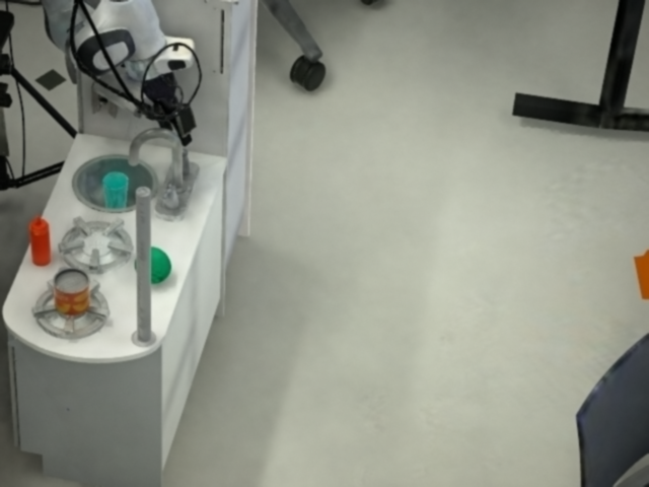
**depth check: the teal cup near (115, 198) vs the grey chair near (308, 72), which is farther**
The grey chair

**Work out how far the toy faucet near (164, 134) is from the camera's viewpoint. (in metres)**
4.23 m

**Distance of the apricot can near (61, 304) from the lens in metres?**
4.05 m

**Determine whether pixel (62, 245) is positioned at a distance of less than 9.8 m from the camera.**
Yep

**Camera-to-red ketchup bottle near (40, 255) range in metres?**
4.17 m

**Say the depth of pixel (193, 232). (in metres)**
4.27 m

